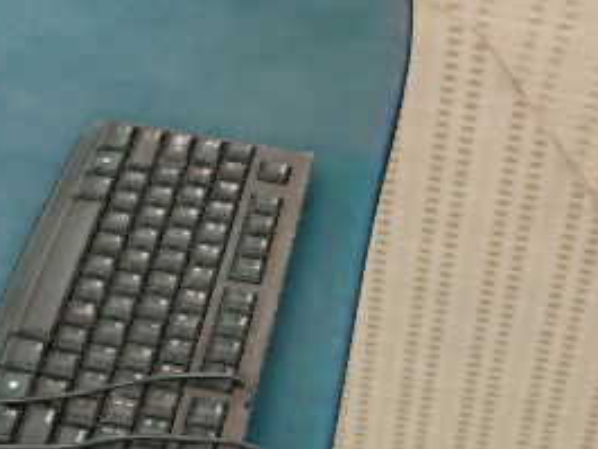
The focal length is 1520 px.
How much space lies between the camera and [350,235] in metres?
0.918

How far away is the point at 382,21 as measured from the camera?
108.4cm

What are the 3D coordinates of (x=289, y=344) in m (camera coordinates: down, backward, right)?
(0.066, -0.850, -0.005)

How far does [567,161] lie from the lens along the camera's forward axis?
1.301 meters

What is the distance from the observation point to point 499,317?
143.8 cm

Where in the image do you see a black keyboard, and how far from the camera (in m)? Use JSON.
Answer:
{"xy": [163, 350], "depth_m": 0.809}

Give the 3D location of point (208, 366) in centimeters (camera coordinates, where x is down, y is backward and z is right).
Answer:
(7.5, -80.2, -4.8)

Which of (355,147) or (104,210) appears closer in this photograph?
(104,210)

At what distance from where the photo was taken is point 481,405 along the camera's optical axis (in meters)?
1.524

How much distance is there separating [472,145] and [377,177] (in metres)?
0.361

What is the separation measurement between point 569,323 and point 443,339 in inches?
4.83

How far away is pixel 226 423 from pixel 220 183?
18.2cm

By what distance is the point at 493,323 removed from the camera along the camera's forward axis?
4.743 feet

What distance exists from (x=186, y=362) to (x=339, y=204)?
17.9 centimetres

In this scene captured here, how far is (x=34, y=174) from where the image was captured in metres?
0.929

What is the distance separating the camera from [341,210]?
0.933 m
